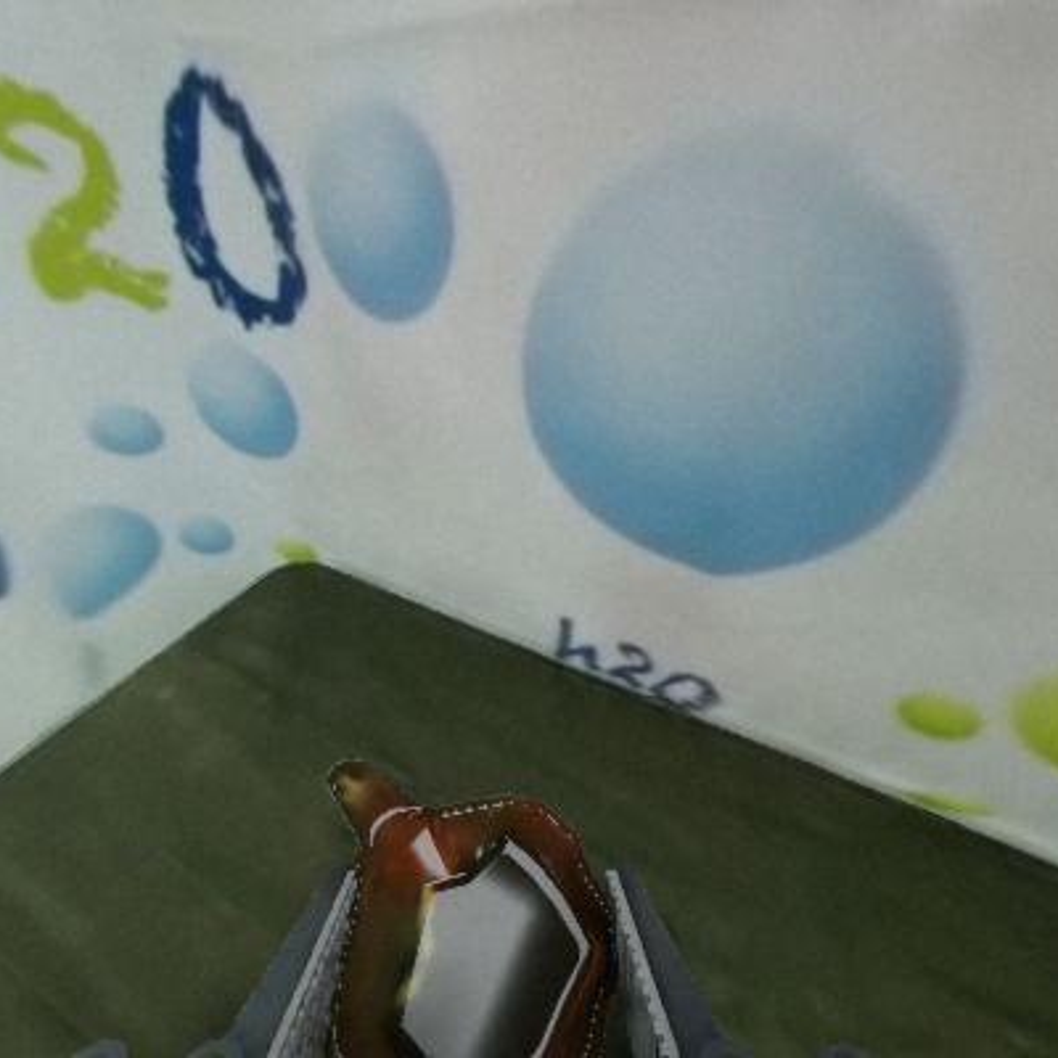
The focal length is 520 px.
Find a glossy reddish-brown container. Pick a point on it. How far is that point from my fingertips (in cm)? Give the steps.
Where the fingertips would meet: at (483, 888), depth ≈ 15.6 cm
Glossy reddish-brown container: at (458, 927), depth ≈ 14.5 cm
Ahead = object depth - fingertip depth = 14.5 - 15.6 = -1.1 cm
Right of the fingertips ≈ -0.6 cm
Down from the fingertips ≈ 0.2 cm
Distance = √(ahead² + right² + down²) = √((-1.1)² + (-0.6)² + 0.2²) = 1.3 cm
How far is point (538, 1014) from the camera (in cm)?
13.0
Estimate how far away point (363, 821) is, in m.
0.16
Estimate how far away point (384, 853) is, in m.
0.15
